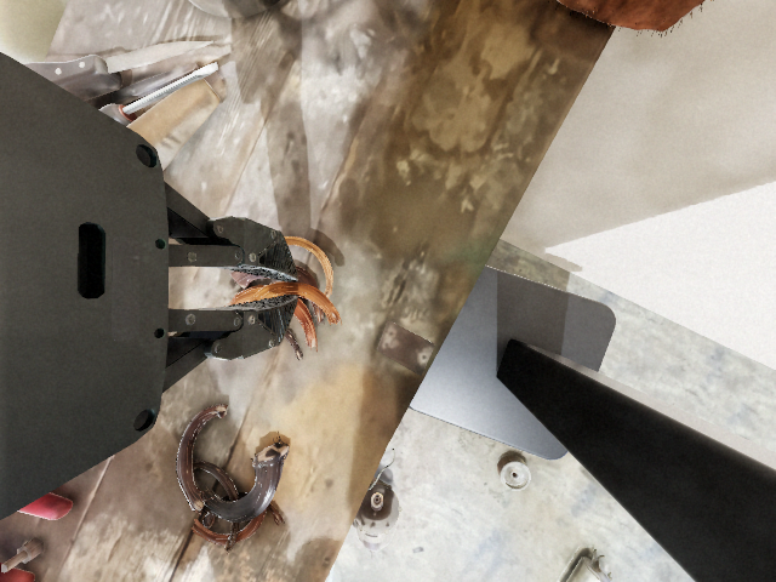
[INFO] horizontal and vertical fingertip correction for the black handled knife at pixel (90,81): 20.6 cm to the left; 19.6 cm up.
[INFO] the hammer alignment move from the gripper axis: 11.5 cm to the left; 15.8 cm up.
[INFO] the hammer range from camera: 22.9 cm.
